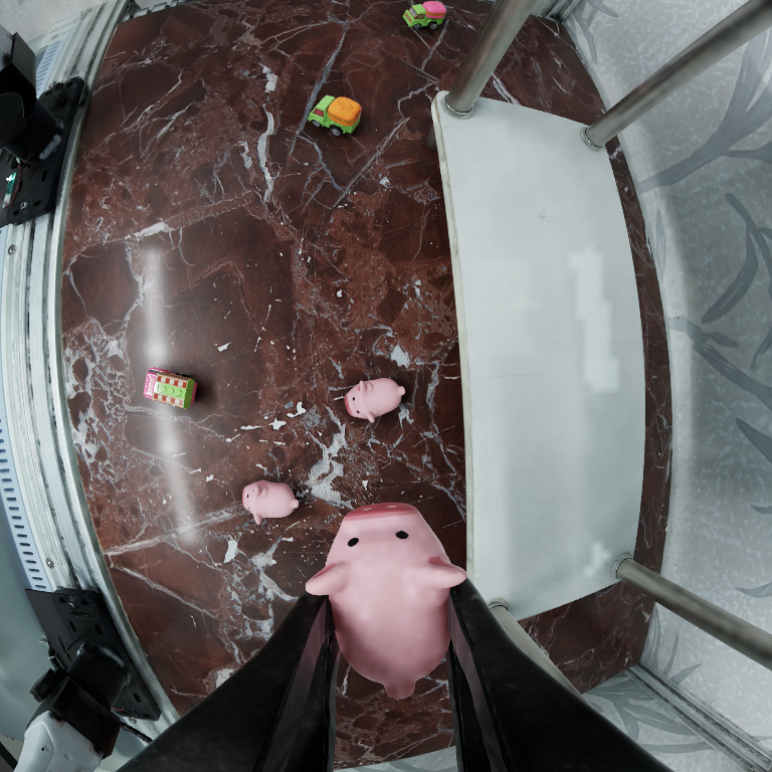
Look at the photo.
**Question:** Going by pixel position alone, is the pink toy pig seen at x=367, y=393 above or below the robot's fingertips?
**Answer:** The pink toy pig seen at x=367, y=393 appears above the robot's fingertips in the image.

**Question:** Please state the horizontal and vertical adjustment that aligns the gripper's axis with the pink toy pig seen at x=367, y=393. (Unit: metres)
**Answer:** Move the gripper 0.016 m left and 0.035 m down.

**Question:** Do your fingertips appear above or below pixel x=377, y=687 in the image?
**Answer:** In the image, the fingertips are above pixel x=377, y=687.

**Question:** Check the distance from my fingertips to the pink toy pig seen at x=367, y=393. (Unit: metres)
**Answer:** Looks like 0.219 m.

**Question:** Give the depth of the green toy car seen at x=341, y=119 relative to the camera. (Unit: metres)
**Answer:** I'd estimate 0.290 m.

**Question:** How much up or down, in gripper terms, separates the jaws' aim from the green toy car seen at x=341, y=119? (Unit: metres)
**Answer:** Roughly 0.207 m up.

